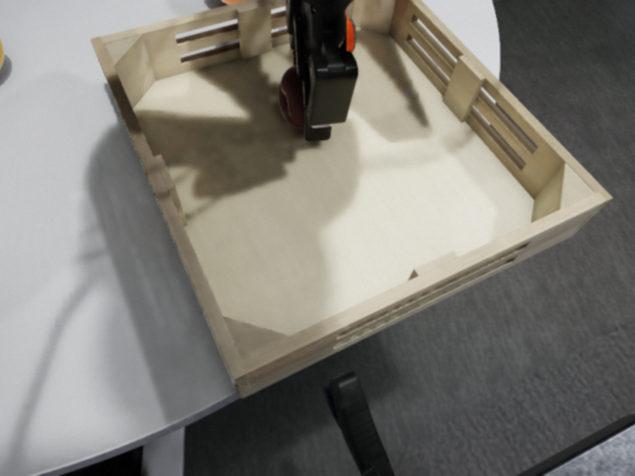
Depth estimate for the wooden crate at (415,222), please. (Unit: inches) Roughly is fine. Number only. 14
Between the wooden crate at (415,222) and the point at (360,356), how far is it, in inches? Roughly is fine. Number only. 30
Tell me the distance from the camera to the point at (511,345). (Unit: inches) Roughly is fine. Number only. 43
